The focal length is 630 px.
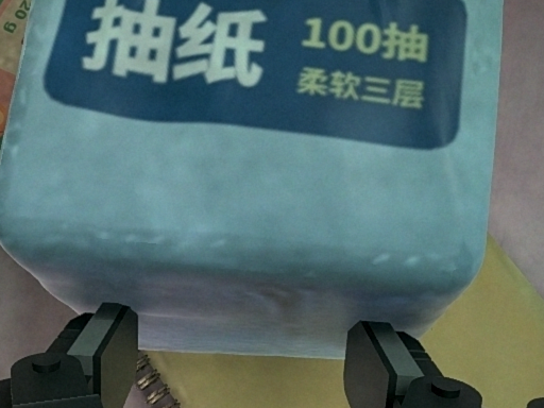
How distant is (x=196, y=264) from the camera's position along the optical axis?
11.6 cm

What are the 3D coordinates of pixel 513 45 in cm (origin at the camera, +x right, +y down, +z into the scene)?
(11.1, -7.3, 30.6)

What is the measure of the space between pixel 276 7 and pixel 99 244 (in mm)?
59

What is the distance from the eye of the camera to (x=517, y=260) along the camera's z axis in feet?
0.905

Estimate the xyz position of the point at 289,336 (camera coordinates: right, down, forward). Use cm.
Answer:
(0.5, 3.5, 16.3)

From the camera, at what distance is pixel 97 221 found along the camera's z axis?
0.373 ft

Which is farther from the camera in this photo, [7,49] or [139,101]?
[7,49]

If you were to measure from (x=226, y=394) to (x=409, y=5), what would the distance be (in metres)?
0.165

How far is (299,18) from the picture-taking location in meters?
0.128

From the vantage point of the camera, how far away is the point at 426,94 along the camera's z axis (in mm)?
124

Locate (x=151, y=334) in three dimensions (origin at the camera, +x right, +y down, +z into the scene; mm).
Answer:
(-33, 36, 170)

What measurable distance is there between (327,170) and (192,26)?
4.0 cm

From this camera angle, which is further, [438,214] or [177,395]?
[177,395]

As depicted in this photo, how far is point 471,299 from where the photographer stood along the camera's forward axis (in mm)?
256

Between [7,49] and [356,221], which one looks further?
[7,49]

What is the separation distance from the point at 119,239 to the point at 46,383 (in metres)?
0.028

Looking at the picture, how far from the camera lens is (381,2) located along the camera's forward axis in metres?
0.130

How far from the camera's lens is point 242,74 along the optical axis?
124 millimetres

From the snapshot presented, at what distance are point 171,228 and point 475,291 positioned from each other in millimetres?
177

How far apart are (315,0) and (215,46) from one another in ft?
0.073

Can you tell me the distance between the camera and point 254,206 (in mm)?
117
